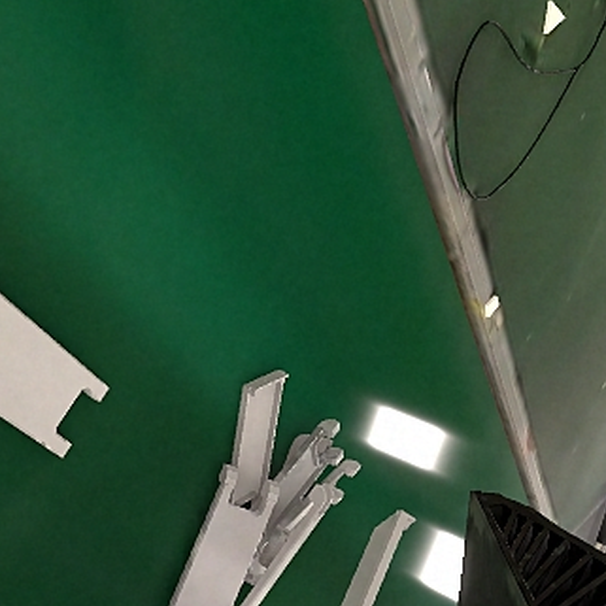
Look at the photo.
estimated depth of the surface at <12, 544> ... 0.386 m
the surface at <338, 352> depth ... 0.606 m
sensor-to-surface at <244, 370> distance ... 0.508 m
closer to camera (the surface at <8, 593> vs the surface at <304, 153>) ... the surface at <8, 593>
